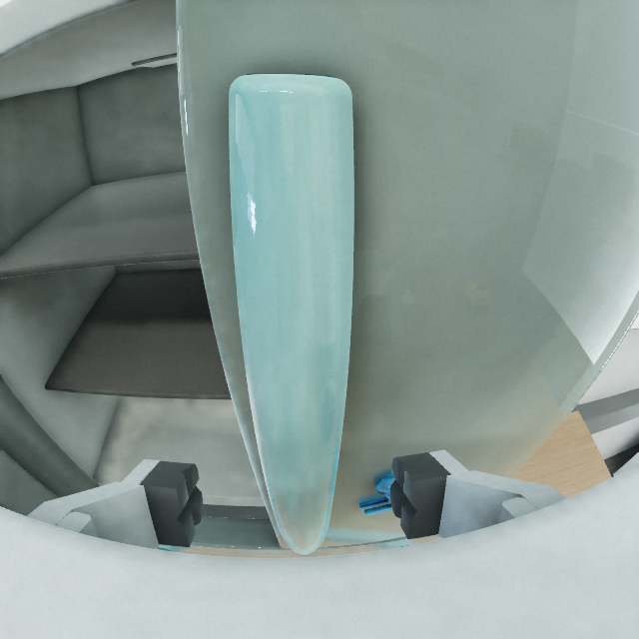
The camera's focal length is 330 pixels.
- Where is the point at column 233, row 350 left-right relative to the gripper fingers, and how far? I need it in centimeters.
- 1.6 cm to the left
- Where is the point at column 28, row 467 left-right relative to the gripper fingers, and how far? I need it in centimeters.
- 19.2 cm to the left
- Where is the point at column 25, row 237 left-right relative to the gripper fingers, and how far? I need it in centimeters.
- 19.2 cm to the left
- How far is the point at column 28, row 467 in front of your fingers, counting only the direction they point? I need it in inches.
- 3.3 in
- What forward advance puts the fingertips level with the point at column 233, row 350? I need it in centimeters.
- 0.6 cm
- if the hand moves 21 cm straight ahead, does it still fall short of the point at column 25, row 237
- no
